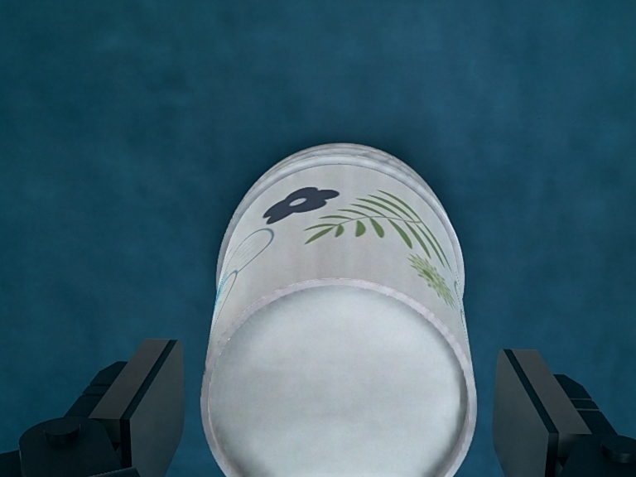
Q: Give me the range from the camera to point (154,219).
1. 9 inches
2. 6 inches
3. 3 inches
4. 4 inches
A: 1
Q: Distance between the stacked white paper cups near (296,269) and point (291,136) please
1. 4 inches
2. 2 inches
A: 1
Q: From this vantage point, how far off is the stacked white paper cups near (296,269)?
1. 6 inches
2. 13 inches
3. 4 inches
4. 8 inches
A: 1
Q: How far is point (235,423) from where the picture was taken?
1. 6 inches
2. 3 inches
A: 1
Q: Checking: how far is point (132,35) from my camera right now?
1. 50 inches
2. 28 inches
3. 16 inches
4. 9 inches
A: 4
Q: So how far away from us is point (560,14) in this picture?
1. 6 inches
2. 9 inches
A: 2
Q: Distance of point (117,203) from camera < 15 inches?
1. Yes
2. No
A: 1
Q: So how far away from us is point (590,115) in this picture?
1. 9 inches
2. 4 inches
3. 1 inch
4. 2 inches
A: 1
